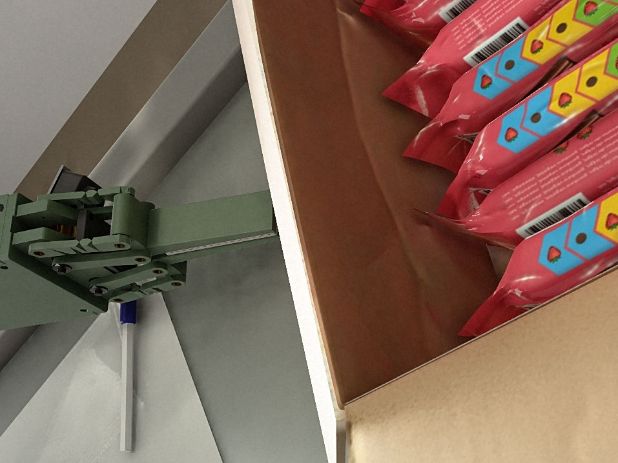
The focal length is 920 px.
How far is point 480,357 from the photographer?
25.4 centimetres

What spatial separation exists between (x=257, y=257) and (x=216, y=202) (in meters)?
0.05

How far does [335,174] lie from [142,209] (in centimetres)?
17.5

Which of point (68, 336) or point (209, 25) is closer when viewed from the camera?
point (209, 25)

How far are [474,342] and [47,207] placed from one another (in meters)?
0.30

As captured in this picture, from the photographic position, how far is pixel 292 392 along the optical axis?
485 millimetres

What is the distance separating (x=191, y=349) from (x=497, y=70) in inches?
10.59

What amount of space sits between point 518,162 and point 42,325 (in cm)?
44.2

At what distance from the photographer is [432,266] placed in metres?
0.37

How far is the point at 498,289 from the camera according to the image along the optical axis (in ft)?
1.16

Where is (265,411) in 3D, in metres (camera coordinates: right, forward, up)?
(-0.023, 0.497, -0.098)

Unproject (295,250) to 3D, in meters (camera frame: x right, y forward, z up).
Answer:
(-0.005, 0.348, -0.007)

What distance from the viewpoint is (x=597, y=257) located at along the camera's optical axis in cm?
32.8

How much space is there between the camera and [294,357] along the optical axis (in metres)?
0.49

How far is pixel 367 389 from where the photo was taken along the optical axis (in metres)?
0.30

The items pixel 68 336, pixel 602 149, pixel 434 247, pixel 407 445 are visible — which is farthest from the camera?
pixel 68 336

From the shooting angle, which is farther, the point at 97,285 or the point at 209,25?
the point at 209,25

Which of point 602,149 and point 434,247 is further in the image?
point 434,247

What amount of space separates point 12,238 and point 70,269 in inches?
1.40

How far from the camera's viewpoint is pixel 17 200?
1.641 ft

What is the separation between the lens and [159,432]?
55.5 centimetres

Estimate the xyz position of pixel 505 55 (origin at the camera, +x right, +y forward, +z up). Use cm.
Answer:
(8.1, 37.8, 7.3)

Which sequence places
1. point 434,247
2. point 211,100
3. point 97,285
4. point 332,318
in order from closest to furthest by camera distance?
1. point 332,318
2. point 434,247
3. point 97,285
4. point 211,100
